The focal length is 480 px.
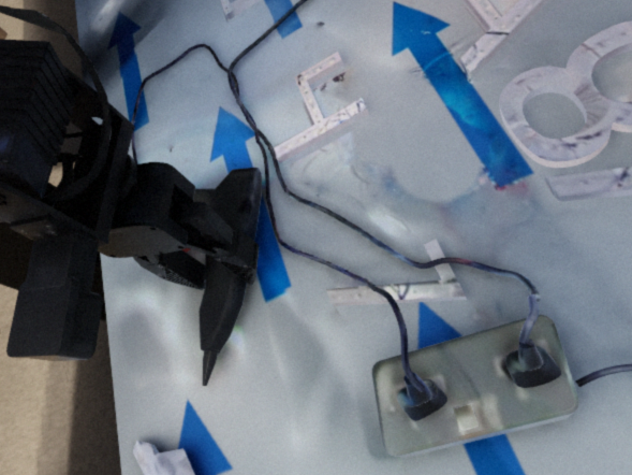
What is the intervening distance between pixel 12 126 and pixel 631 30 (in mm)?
485

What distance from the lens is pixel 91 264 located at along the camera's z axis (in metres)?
0.296

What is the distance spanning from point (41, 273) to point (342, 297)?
0.795 ft

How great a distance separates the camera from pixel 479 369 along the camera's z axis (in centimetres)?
33.1

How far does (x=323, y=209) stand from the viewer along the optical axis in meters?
0.465

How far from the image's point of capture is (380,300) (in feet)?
1.354

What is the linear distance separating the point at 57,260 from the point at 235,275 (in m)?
0.194

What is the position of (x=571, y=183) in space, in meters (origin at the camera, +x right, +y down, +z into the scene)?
(0.204, -0.043, 0.399)

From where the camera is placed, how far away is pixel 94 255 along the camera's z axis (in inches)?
11.80

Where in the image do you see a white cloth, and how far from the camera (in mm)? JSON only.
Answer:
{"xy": [164, 474], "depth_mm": 403}

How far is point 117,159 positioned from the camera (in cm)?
33.0

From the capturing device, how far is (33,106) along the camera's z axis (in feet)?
0.871

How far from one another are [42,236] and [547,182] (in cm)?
38.4

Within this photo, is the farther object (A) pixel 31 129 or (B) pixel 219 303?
(B) pixel 219 303

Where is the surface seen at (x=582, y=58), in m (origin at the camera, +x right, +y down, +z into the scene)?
(0.231, -0.155, 0.441)

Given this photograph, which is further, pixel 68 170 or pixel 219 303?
pixel 219 303

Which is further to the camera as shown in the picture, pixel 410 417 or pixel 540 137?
pixel 540 137

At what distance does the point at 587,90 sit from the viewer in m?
0.427

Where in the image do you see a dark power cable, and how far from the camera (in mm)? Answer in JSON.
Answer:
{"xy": [523, 279], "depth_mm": 351}
